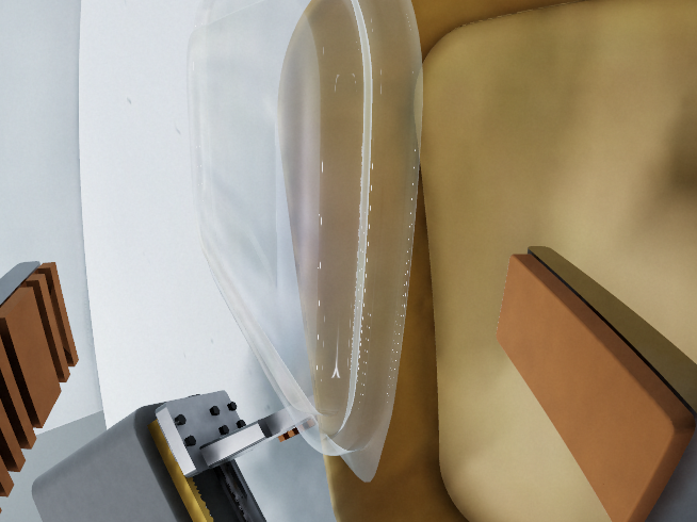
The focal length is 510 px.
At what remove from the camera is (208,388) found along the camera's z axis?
0.309 m

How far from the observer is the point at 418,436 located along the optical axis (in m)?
0.148

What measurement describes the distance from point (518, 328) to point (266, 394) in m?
0.197

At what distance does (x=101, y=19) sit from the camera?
30.7 cm

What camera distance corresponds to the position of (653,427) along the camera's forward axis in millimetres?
39

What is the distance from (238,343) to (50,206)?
0.324 metres

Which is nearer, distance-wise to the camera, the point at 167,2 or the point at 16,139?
the point at 167,2

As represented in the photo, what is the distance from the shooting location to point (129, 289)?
399 millimetres

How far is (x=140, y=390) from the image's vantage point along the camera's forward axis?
0.471m

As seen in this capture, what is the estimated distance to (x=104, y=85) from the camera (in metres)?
0.329

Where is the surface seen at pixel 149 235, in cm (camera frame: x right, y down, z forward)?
(-13.2, -1.8, 32.3)

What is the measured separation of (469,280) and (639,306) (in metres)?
0.046

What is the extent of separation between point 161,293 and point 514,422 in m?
0.270

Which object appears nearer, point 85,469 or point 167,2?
point 85,469

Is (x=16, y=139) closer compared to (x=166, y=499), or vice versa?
(x=166, y=499)

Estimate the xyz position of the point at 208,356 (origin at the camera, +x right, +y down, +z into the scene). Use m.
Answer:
(-0.084, 0.057, 0.294)

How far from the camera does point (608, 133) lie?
0.092m

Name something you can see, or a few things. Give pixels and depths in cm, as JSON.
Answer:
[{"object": "clear takeout box lid", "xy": [301, 41], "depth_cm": 8.5}]
